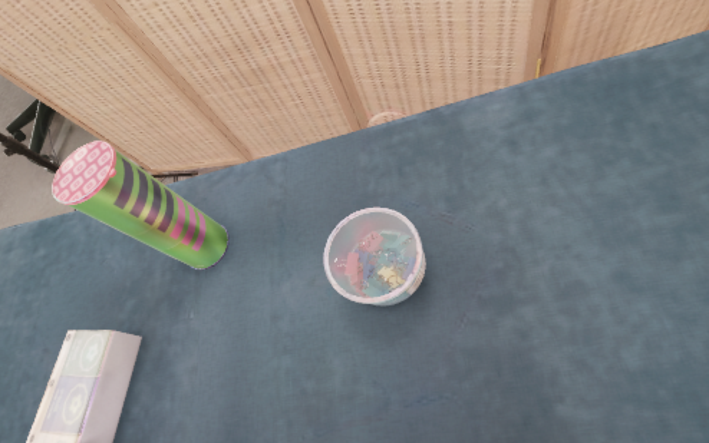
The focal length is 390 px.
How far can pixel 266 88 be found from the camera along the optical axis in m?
1.12

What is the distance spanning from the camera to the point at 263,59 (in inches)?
39.98

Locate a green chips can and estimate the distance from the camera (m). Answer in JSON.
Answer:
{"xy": [137, 210], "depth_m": 0.400}

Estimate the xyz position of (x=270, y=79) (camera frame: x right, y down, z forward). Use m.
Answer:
(-0.238, -0.405, 1.081)

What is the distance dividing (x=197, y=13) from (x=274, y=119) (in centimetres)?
39.2

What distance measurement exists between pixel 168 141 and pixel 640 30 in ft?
4.87

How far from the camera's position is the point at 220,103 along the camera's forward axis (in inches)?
47.89

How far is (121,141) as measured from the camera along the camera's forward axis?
145.5cm

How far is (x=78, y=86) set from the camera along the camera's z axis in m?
1.19

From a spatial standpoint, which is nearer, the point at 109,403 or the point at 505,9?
the point at 109,403

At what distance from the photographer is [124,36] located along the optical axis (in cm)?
101.1

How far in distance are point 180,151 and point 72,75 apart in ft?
1.37

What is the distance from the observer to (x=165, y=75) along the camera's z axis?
112.2cm

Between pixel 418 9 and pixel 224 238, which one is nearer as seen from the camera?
pixel 224 238

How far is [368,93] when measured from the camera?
3.535ft

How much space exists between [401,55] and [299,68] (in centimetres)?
27.6

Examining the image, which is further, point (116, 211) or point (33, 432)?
point (33, 432)

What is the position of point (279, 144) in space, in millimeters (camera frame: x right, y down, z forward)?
(-271, -283, 1377)
